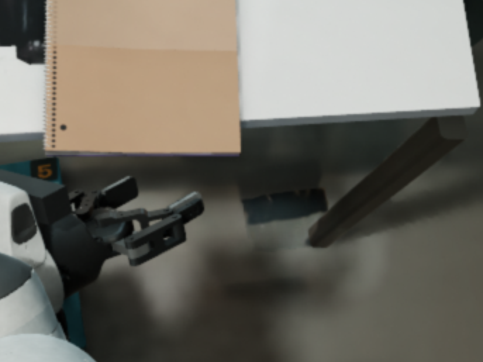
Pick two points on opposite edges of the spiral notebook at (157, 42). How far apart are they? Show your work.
True size ≈ 20.2 cm
Edges: (45, 42), (236, 42)
Apparent size = 236 - 45 = 191 px
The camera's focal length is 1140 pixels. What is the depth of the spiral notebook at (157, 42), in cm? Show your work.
Depth = focal length · true size / apparent size = 1140 · 20.2 / 191 = 120.6 cm
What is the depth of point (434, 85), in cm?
131.2
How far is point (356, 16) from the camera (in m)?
1.316
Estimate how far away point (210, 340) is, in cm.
189.9
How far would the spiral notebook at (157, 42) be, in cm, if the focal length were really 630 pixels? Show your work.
Depth = focal length · true size / apparent size = 630 · 20.2 / 191 = 66.6 cm
